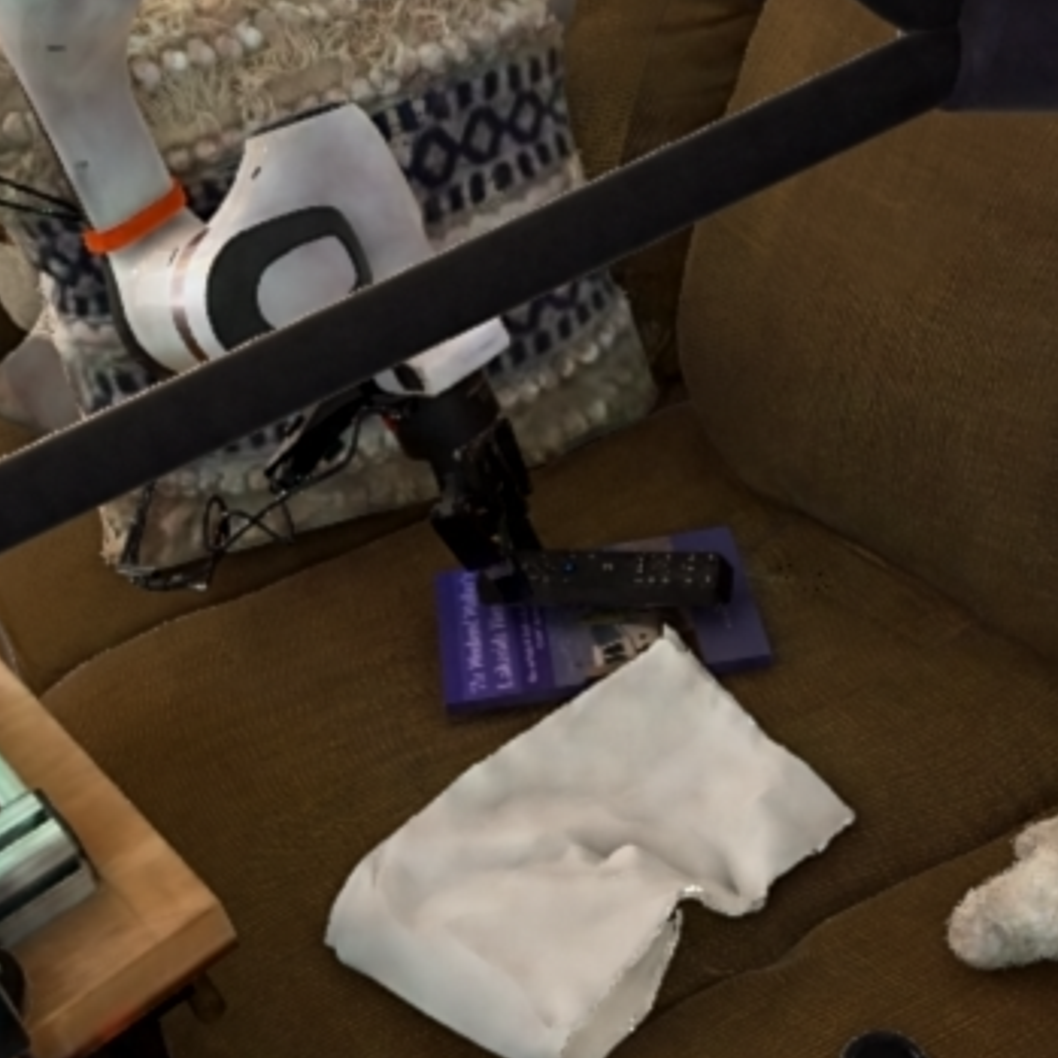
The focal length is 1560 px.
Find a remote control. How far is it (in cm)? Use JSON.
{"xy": [680, 574], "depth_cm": 109.5}
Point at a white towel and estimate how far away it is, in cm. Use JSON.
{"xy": [583, 910], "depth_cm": 88.1}
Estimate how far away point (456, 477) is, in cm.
104.8
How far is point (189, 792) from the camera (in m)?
1.064
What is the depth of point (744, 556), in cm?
118.5
